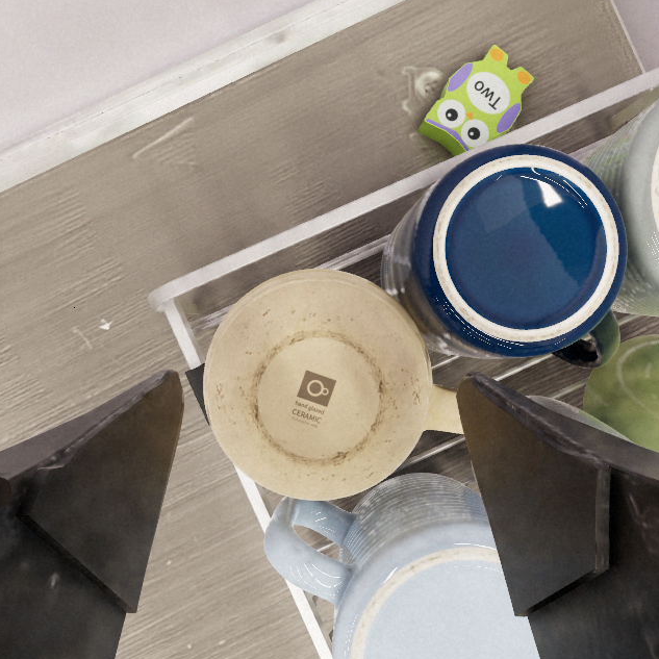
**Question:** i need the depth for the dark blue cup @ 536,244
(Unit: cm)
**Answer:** 17.5 cm

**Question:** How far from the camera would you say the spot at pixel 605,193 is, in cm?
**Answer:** 17.4 cm

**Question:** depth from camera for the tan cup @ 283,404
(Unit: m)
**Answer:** 0.169 m

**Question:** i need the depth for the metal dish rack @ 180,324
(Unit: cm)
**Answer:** 23.3 cm

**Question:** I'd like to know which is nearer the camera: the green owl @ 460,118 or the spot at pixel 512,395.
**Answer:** The spot at pixel 512,395

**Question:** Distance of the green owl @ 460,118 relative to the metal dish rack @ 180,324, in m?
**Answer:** 0.209 m

